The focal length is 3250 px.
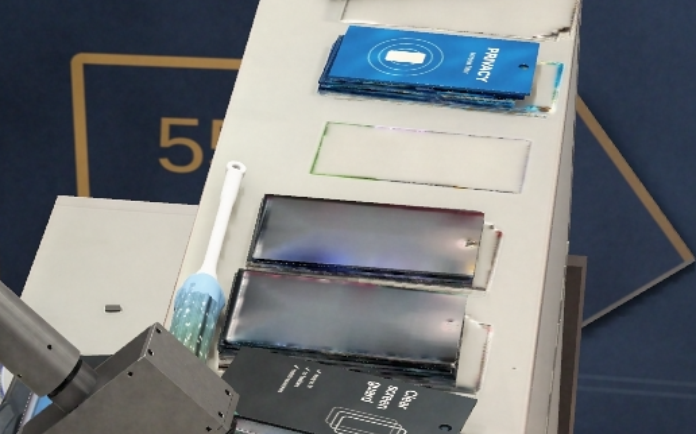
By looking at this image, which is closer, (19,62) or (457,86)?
(457,86)

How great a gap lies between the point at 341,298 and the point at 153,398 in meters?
0.440

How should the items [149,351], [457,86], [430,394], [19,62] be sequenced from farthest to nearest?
[19,62], [457,86], [430,394], [149,351]

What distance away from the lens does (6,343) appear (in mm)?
2259

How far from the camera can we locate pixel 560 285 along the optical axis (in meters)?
3.229

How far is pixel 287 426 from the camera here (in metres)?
2.511

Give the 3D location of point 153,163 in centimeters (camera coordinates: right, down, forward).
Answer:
(-25.6, -7.0, 427.3)

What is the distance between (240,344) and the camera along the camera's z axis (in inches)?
103.48

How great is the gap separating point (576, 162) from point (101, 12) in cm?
64.6

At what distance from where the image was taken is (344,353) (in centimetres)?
261.5

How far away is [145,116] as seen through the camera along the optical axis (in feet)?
13.886

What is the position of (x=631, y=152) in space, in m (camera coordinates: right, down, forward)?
(0.371, -0.084, 4.237)

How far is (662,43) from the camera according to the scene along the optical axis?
414.4 centimetres

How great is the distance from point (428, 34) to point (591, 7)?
1.102 meters

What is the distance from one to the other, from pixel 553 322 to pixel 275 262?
445 mm

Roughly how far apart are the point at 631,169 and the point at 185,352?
2.030 meters

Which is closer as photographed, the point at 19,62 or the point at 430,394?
the point at 430,394

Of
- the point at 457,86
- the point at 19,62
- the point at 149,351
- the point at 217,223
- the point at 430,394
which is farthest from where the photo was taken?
the point at 19,62

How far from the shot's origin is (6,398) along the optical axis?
3.107m

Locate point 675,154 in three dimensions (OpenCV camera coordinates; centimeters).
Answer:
(42.6, -8.2, 423.0)

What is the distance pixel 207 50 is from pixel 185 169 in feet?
0.613

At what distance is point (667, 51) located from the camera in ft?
13.615

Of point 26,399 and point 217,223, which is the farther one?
point 26,399
